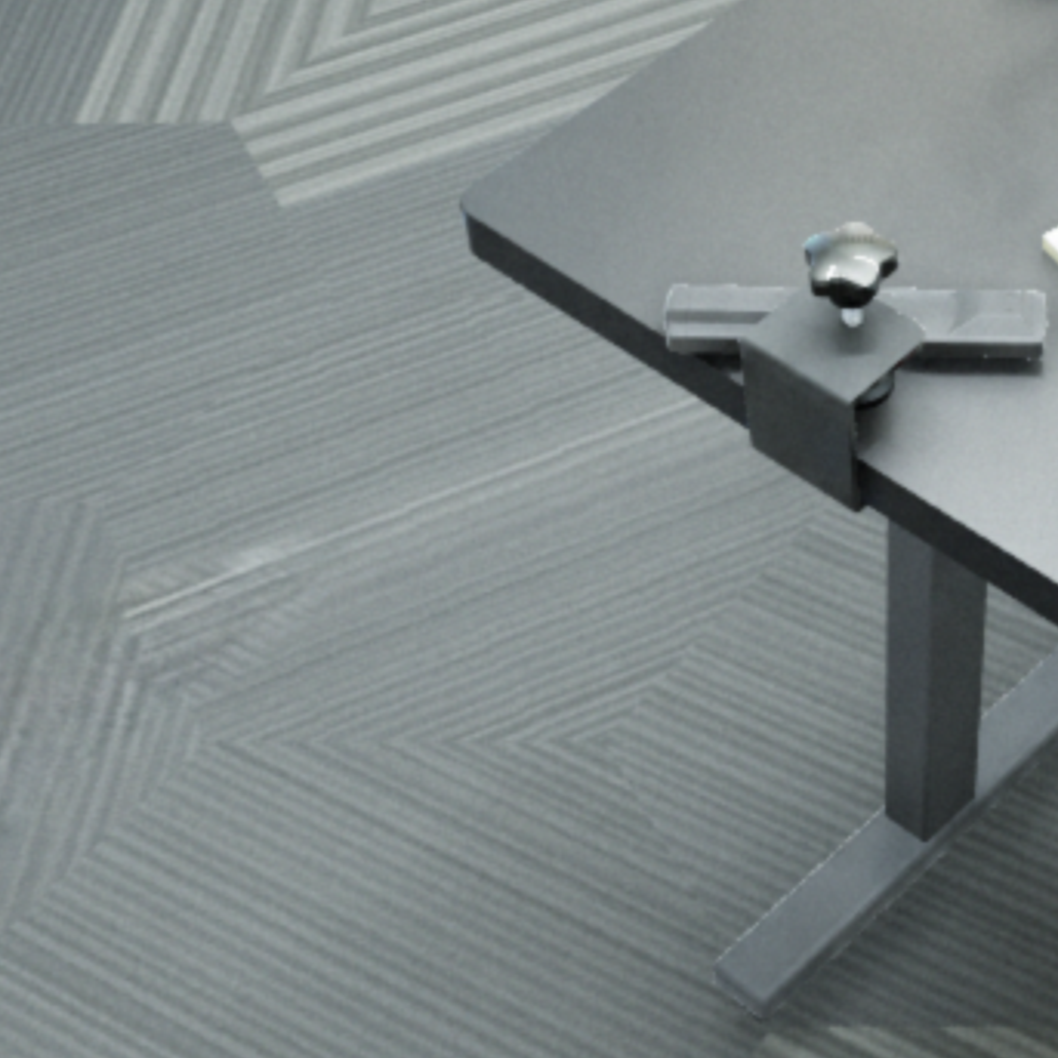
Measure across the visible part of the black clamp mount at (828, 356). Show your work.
Physical size ≈ 8.2 cm
Edges: (749, 329), (893, 379)
Size in the image = sqrt((893 - 749)^2 + (379 - 329)^2) = 152 px
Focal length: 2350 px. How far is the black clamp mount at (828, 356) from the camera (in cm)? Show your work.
Distance from the camera = focal length * physical size / size in the image = 2350 * 8.2 / 152 = 126.8 cm
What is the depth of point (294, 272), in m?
2.61
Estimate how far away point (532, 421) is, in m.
2.46
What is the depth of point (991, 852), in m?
2.12
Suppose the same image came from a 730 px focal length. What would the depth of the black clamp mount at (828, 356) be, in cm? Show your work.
Distance from the camera = focal length * physical size / size in the image = 730 * 8.2 / 152 = 39.4 cm
